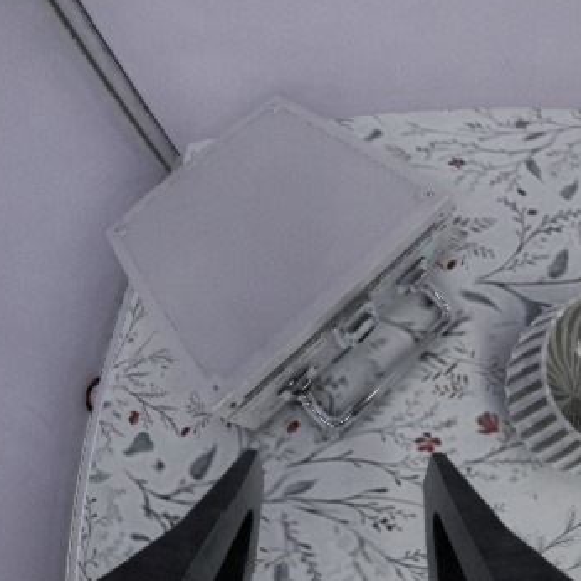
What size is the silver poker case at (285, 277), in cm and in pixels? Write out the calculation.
Actual size ≈ 19.6 cm
Edges: (179, 366), (415, 169)
Apparent size = √((415 - 179)² + (366 - 169)²) = 307 px
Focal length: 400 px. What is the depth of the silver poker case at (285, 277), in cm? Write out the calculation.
Distance = focal length × actual size / apparent size = 400 × 19.6 / 307 = 25.5 cm
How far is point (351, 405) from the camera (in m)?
0.25
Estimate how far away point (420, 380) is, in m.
0.25
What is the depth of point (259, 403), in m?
0.23
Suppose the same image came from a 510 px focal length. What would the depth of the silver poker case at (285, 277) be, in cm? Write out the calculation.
Distance = focal length × actual size / apparent size = 510 × 19.6 / 307 = 32.6 cm
